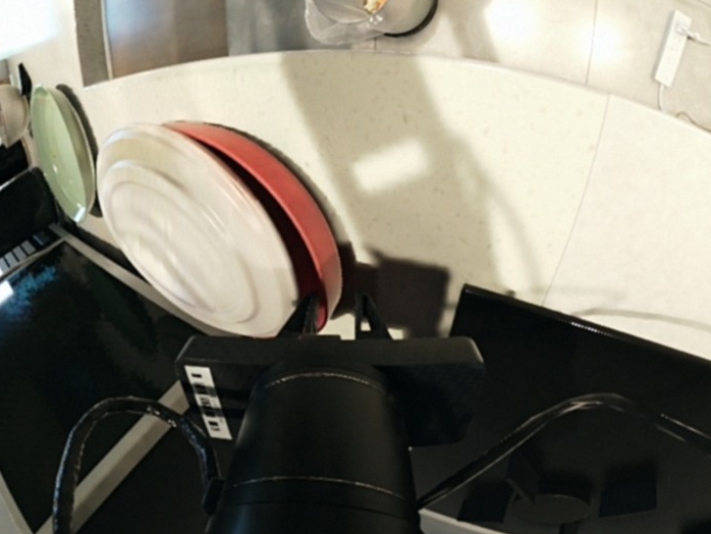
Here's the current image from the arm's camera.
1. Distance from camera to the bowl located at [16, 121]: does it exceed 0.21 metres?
Yes.
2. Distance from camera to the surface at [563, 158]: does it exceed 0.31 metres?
No.
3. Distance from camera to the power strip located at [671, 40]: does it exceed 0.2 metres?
Yes.
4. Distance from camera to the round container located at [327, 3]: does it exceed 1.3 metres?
No.
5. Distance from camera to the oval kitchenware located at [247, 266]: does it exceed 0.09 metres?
Yes.
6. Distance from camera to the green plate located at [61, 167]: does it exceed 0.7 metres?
No.
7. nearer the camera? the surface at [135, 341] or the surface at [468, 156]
The surface at [468, 156].
